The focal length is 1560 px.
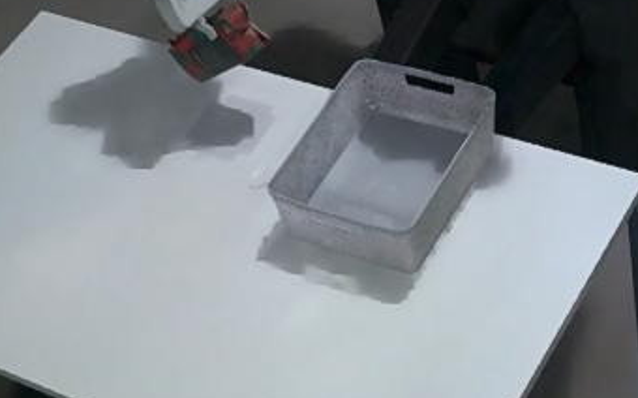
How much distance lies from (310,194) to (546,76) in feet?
2.275

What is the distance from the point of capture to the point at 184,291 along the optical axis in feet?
8.799

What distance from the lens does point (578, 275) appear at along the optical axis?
2.526 meters

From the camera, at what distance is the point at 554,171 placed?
2.683 meters

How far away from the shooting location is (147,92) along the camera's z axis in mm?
3039

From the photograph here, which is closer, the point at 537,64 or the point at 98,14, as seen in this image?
the point at 537,64

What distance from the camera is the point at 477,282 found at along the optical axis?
2560 millimetres

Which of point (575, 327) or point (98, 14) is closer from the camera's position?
point (575, 327)

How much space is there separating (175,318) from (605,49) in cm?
113.7

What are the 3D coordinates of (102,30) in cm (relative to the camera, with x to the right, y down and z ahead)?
(-44.1, -34.2, 319.3)

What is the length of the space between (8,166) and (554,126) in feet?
4.660

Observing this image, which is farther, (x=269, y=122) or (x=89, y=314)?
(x=269, y=122)

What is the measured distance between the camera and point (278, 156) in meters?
2.849

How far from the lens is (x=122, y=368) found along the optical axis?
8.527 ft

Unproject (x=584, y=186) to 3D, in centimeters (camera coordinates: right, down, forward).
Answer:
(45.1, -2.1, 264.7)

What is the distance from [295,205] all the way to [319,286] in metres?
0.144

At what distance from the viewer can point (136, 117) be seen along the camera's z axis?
9.842 feet
